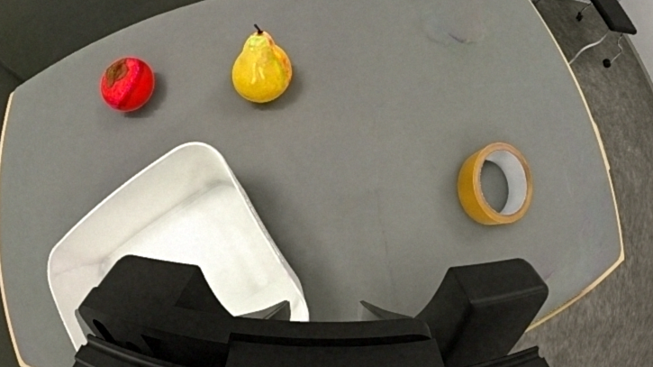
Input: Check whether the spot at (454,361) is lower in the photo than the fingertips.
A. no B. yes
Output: B
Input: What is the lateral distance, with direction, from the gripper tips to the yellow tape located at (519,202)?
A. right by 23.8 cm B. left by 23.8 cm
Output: A
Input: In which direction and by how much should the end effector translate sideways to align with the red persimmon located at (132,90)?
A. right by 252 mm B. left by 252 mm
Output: B
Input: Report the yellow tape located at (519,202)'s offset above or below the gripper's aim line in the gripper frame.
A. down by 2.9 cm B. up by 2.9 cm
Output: A
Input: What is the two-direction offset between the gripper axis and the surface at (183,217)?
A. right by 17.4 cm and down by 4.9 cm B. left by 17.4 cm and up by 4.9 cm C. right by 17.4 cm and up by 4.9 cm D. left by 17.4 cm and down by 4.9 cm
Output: D
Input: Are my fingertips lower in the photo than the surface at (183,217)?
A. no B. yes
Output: B
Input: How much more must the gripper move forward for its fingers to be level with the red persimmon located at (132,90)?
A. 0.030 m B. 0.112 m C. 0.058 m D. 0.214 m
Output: D
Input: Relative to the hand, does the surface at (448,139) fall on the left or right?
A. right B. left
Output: A
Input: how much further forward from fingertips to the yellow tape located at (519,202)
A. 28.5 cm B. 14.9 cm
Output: B
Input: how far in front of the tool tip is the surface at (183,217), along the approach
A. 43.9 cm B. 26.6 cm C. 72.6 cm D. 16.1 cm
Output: D
